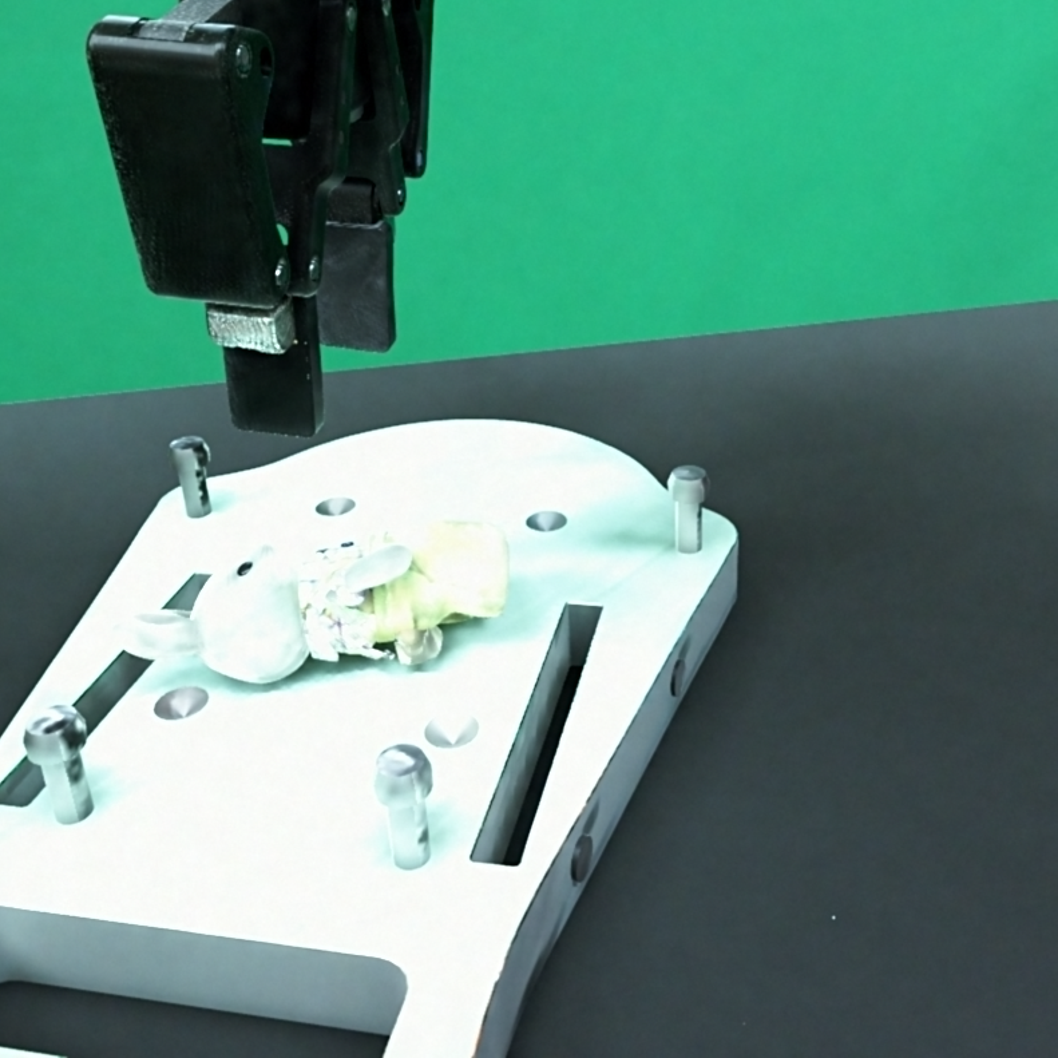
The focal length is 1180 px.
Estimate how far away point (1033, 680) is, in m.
0.326
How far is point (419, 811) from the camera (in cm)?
23.6
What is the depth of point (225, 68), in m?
0.215
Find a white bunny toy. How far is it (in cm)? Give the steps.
Position in the image: (284, 601)
Edges: (109, 630), (508, 582)
Apparent size = √((508 - 109)² + (630 - 582)²) = 402 px
Physical size ≈ 9.4 cm
Distance = focal length × physical size / apparent size = 1180 × 9.4 / 402 = 27.6 cm
